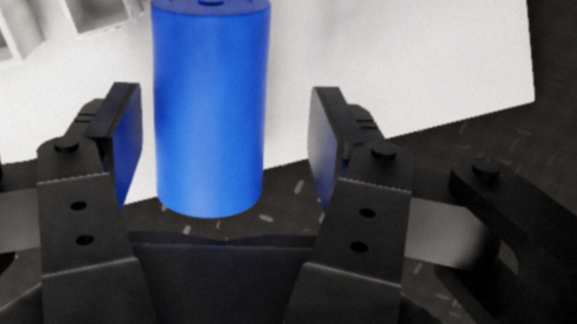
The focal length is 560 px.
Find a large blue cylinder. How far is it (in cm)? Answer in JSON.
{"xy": [229, 36], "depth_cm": 13.8}
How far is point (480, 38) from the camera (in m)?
0.170
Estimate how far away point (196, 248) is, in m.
0.087
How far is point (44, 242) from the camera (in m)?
0.079
